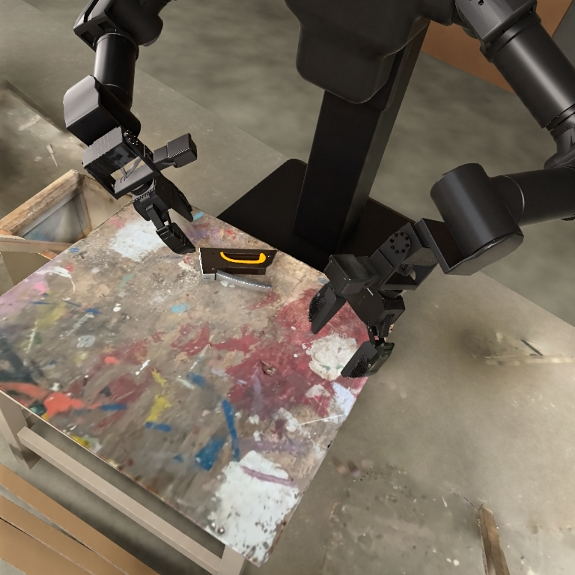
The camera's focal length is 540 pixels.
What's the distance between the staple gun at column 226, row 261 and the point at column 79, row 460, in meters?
0.7 m
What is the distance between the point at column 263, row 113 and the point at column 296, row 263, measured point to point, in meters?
1.5 m
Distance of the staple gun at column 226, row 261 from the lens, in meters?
1.2 m
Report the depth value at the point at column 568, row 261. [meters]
2.1 m
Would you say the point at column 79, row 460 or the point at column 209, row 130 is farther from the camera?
the point at column 209, row 130
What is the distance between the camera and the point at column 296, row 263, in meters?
1.2 m
